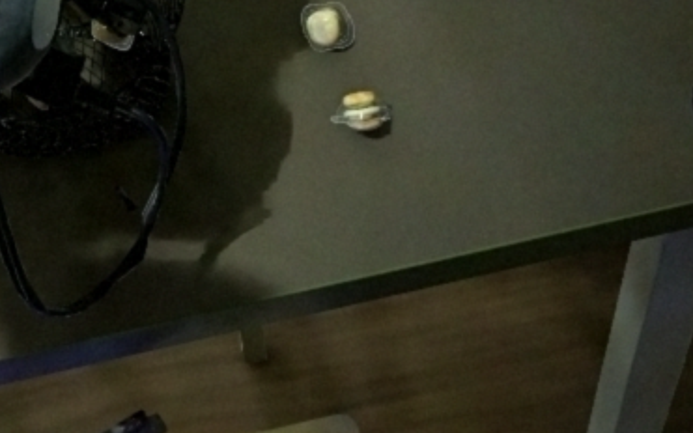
what's the gap in depth from the packaged hamburger at <361, 109> to the spot at pixel <509, 413>
I need it in m. Just the number.
0.90
Tell me the distance from the viewpoint to the spot at pixel <111, 209>. I need it in m. Just the number.
1.41
Estimate the camera's range to the spot at pixel <75, 38>. I need it in m. Just the number.
1.48
